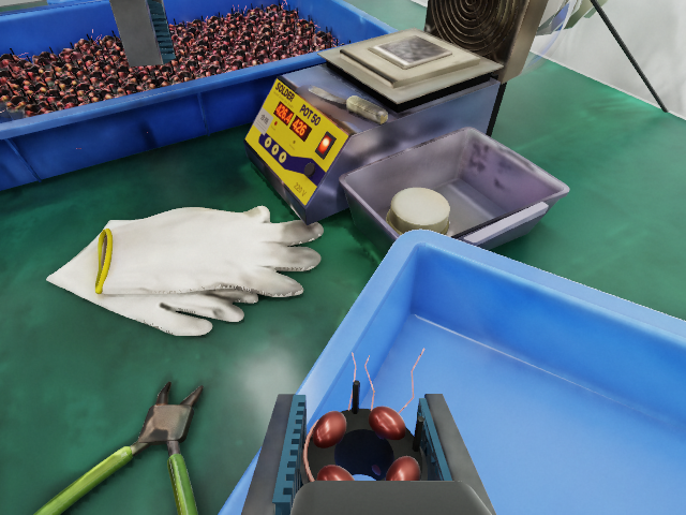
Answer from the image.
which is deeper the spot at pixel (310,170) or the spot at pixel (81,421) Answer: the spot at pixel (310,170)
How far is the spot at pixel (310,170) to the tool handle at (377,116)? (in centimeters) Answer: about 7.5 centimetres
Estimate the real-world distance between the green handled pliers at (158,422) and the white gloves at (129,270). (in centimeters) Answer: about 13.5 centimetres
Quick one: depth of the spot at pixel (397,485)? (in centimeters) Answer: about 5.1 centimetres
Going by depth from the camera, is the tool handle at (377,116) the nearer one relative to the copper coil at (379,440)? Answer: nope
Can you tell how far the green handled pliers at (158,422) is from the camera? (in centimeters) Answer: about 25.9 centimetres
If you measured straight from the spot at pixel (640,287) to the copper coil at (379,440) with a ruler, what would you get? (in centimeters) Answer: about 33.4 centimetres
